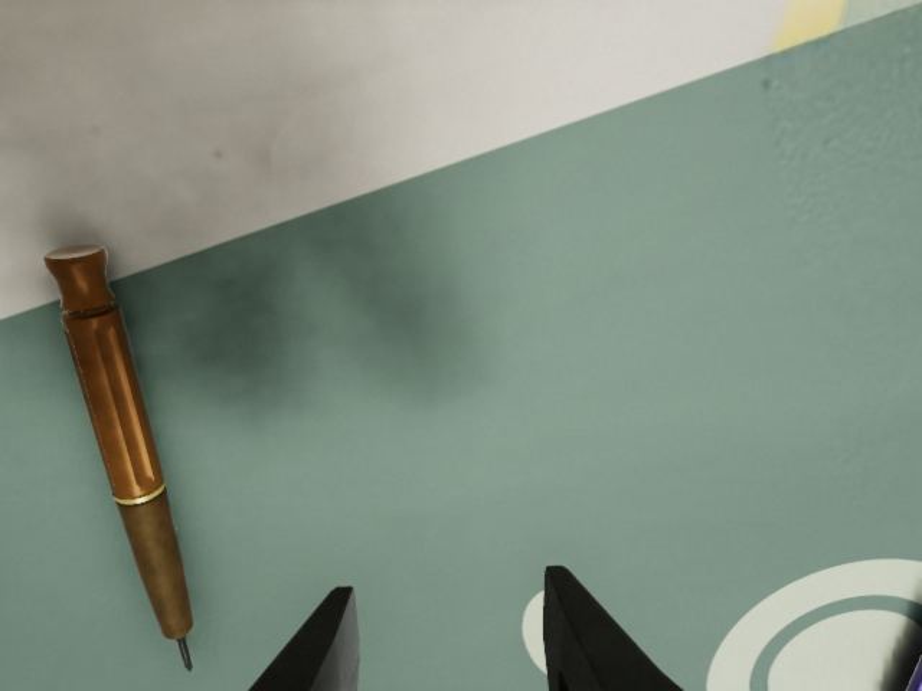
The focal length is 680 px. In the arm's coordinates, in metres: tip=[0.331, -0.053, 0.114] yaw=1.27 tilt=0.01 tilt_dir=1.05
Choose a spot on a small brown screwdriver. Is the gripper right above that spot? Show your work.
Small brown screwdriver: pixel (107, 363)
Spot straight below the gripper: (446, 476)
Offset right in the image: about -0.058 m
Offset up in the image: about 0.032 m
Image right, in the arm's axes = (cos(yaw), sin(yaw)) = (cos(1.27), sin(1.27)) = (0.296, 0.955)
Image up, in the arm's axes = (-sin(yaw), cos(yaw)) = (-0.955, 0.296)
Move = offset right * image right + offset up * image up = -0.058 * (0.296, 0.955) + 0.032 * (-0.955, 0.296) = (-0.048, -0.046) m
Target = tip + move = (0.331, -0.053) + (-0.048, -0.046) = (0.283, -0.099) m
Length of the move = sqrt((-0.048)^2 + (-0.046)^2) = 0.066 m
Lined up (within 0.02 m)? 0.066 >= 0.02, so no
